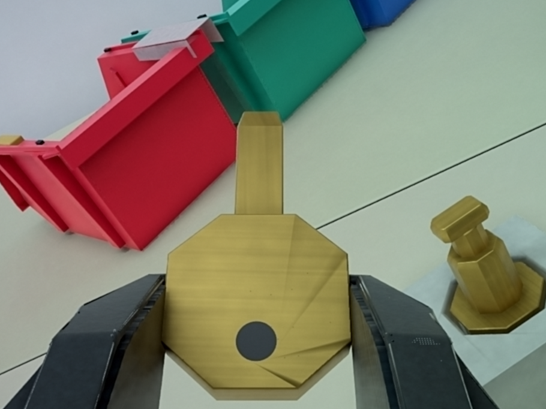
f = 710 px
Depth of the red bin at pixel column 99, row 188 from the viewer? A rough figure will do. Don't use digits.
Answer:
thirty-eight centimetres
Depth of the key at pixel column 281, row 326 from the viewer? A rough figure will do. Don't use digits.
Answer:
ten centimetres
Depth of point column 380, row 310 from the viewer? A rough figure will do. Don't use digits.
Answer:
nine centimetres
